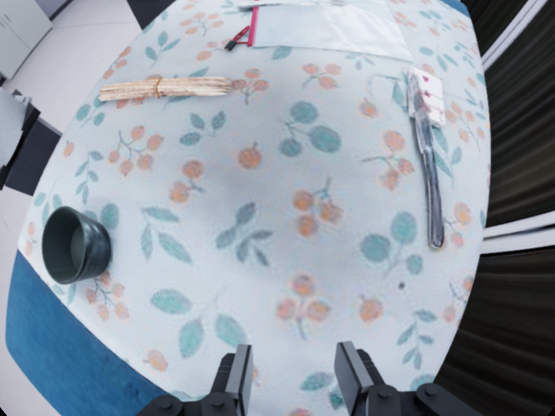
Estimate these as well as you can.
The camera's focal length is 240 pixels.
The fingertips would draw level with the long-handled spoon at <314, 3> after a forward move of 20.2cm.
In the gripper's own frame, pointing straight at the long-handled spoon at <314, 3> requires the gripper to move up.
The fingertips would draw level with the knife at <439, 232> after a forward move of 10.3cm.
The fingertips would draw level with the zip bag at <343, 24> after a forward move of 19.9cm.
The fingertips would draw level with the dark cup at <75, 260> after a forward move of 9.9cm.
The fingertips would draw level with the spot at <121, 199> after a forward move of 12.8cm.
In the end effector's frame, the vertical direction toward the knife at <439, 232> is up.
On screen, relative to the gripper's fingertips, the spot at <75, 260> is higher.
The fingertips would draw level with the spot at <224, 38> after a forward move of 19.1cm.
